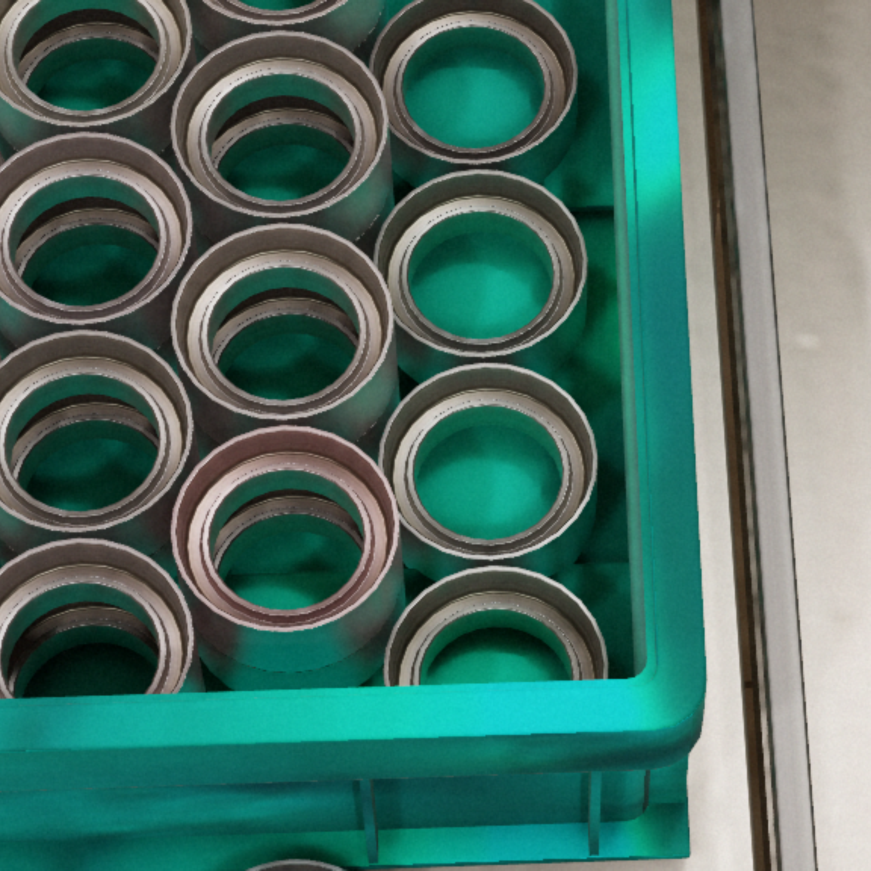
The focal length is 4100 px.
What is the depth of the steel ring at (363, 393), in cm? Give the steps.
True size ~ 7.0 cm
Opposite edges: (172, 335), (394, 332)
Size in pixels = sqrt((394 - 172)**2 + (335 - 332)**2) = 222 px
Distance from the camera = focal length * true size / size in pixels = 4100 * 7.0 / 222 = 129.3 cm
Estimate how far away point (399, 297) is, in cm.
134.5
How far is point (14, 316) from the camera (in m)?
1.29
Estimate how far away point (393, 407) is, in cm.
132.6
